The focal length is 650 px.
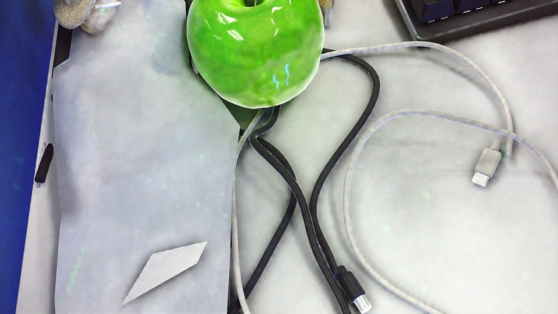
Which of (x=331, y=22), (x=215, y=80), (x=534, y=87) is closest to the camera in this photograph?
(x=215, y=80)

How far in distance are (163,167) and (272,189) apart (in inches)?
2.73

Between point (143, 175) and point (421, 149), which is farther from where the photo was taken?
point (421, 149)

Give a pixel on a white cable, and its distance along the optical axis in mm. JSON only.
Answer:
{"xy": [508, 113], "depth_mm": 390}

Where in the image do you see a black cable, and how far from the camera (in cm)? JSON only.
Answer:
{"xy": [353, 291], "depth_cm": 33.6}

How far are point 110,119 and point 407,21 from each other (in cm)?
20.6

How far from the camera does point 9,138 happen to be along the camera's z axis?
1.224 feet

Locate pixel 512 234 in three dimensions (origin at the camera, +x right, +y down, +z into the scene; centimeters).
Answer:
(12.8, 4.3, 35.6)

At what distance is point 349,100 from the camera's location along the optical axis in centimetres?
41.4

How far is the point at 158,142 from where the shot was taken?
1.156 ft

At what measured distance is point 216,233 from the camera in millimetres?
341

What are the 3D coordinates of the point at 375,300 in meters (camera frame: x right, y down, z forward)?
(0.051, 0.075, 0.343)

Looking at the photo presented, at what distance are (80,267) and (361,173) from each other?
16.5 centimetres

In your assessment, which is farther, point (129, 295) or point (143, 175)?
point (143, 175)

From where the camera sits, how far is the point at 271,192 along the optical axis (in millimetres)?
382

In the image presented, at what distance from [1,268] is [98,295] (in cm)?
6.1

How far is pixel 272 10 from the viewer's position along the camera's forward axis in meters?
0.348

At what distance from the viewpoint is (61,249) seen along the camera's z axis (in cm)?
33.0

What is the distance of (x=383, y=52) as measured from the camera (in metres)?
0.433
